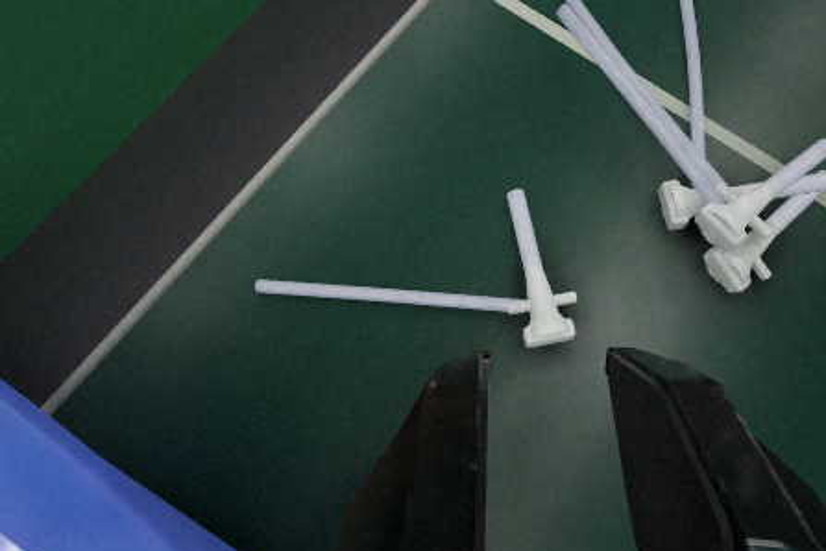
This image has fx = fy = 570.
[request] From the tips of the fingers, how far forward along the approach axis is the surface at [146, 209], in centimeters? Reply in plain English.
[reply] 6.4 centimeters.
[request] How big is the gap between the gripper tips and the surface at [69, 26], in centimeters? Reply in plain English.
[reply] Roughly 19.4 centimeters.
[request] Compute the distance along the gripper's forward axis from the finger tips to the surface at [682, 230]. Give it in centimeters. Reply in plain English.
[reply] Roughly 6.6 centimeters.
[request] How far is the surface at [146, 209] from the tool's pointing line, up or down, in the wrist camera image, in centimeters? Reply in plain English.
[reply] Roughly 0.6 centimeters up.
[request] In the photo, does the surface at [146, 209] appear to the left of the hand?
[reply] yes
[request] Which way should I jog the tool to line it up with the surface at [682, 230], left or right? Reply in plain English.
[reply] It's right for the surface at [682, 230].
